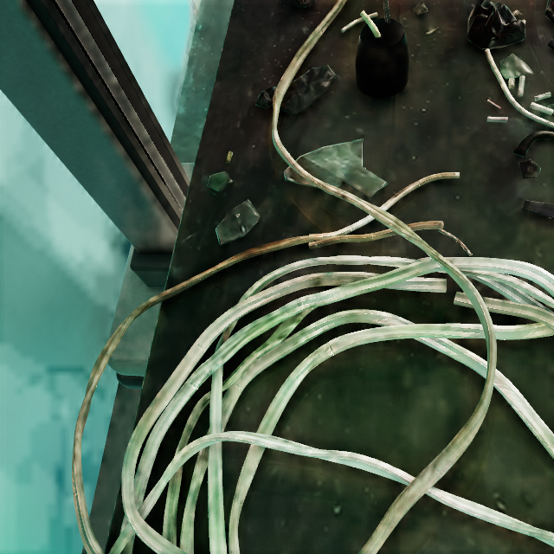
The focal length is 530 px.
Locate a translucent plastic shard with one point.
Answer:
[245, 212]

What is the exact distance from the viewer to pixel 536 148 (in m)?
0.370

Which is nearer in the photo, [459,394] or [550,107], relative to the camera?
[459,394]

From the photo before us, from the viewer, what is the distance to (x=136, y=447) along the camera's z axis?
0.303 m

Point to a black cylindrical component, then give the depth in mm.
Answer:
(385, 62), 384 mm

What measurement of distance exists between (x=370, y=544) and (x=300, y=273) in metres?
0.170

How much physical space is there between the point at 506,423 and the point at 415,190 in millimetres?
164

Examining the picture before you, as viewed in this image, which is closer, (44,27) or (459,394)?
(459,394)

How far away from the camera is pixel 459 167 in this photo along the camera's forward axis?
374 millimetres

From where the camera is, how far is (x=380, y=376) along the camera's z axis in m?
0.319

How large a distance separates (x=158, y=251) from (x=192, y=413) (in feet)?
2.168

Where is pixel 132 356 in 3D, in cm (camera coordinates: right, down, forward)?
(-26.5, 14.5, 97.5)

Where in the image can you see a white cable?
[379,280]

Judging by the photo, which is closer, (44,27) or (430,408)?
(430,408)

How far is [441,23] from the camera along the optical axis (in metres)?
0.437

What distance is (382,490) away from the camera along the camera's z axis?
0.292 metres

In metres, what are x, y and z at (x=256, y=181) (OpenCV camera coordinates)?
(-0.015, -0.072, 0.399)

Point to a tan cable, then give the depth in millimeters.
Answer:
[425,484], 263 millimeters

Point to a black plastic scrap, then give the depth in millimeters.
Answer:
[294,98], 421 millimeters

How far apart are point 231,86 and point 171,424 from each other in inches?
10.93

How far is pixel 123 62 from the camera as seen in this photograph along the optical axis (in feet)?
2.186

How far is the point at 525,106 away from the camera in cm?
38.7
